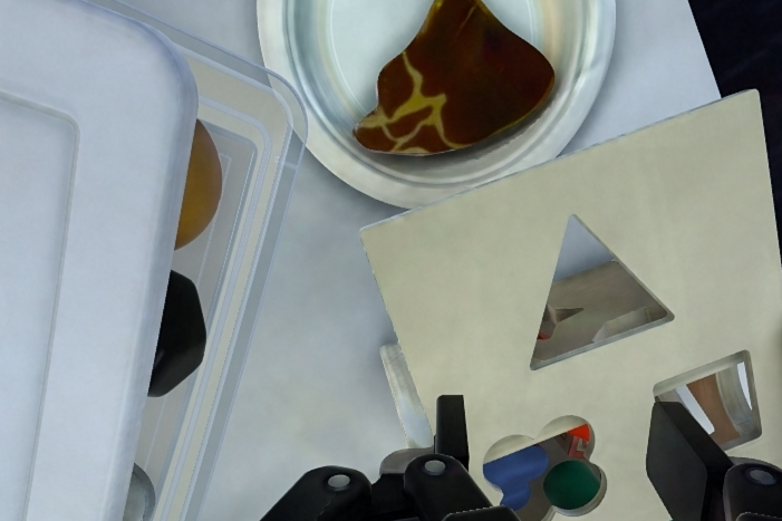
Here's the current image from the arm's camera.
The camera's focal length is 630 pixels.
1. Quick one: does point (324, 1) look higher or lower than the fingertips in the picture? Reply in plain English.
In the picture, point (324, 1) appears higher than the fingertips.
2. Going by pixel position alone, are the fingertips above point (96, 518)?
Yes.
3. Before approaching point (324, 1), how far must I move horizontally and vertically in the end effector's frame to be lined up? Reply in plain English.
You'd move 8.2 cm to the left and 13.0 cm up.
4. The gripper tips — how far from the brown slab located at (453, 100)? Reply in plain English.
16.9 cm away.
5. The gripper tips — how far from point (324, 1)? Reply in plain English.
21.0 cm away.
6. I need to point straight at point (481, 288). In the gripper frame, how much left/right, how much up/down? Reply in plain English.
To center point (481, 288) on the tool axis, the gripper moves 1.9 cm to the left and 3.2 cm up.
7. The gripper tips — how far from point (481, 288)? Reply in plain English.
4.6 cm away.
